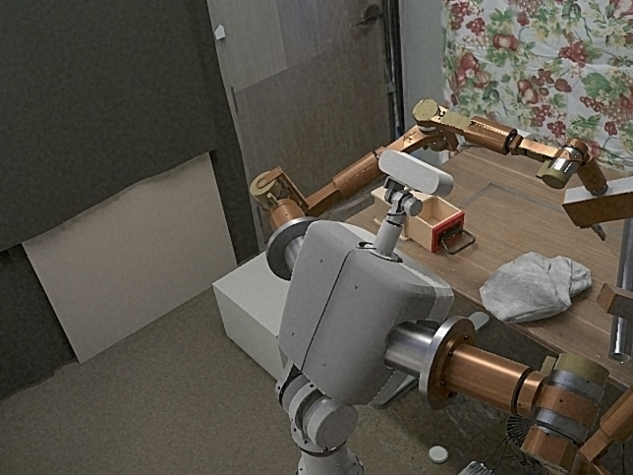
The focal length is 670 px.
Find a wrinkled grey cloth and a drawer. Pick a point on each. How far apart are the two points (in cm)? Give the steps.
Wrinkled grey cloth: at (518, 286), depth ≈ 165.4 cm
Drawer: at (434, 218), depth ≈ 201.7 cm
Gap across the image ≈ 22.2 cm
Depth gap = 201.7 - 165.4 = 36.3 cm
Total distance = √(gap across the image² + depth gap²) = √(22.2² + 36.3²) = 42.6 cm
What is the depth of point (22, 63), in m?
2.382
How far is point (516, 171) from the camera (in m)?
2.166
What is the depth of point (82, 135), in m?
2.638
